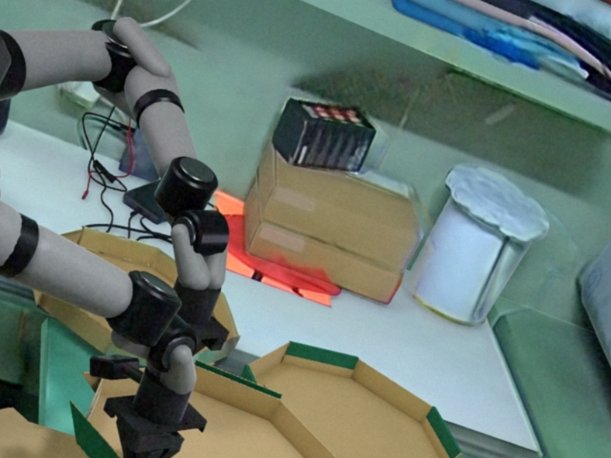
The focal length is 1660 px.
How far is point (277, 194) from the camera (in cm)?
279.6
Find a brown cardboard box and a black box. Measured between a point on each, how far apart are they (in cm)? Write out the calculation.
Brown cardboard box: pixel (322, 254), depth ≈ 286.1 cm
Black box: pixel (298, 133), depth ≈ 283.9 cm
Gap in the image plane ≈ 21.0 cm
Depth gap = 286.1 − 283.9 = 2.2 cm
Total distance = √(gap in the image plane² + depth gap²) = √(21.0² + 2.2²) = 21.1 cm
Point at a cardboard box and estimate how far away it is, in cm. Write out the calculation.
Location: (305, 211)
Opposite edges: (255, 175), (420, 241)
Span in pixels = √((420 − 255)² + (241 − 175)²) = 178 px
Physical span ≈ 32.1 cm
Depth = focal length × physical span / span in pixels = 1660 × 32.1 / 178 = 299.4 cm
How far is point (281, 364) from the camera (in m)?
2.508
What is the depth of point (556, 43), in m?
2.740
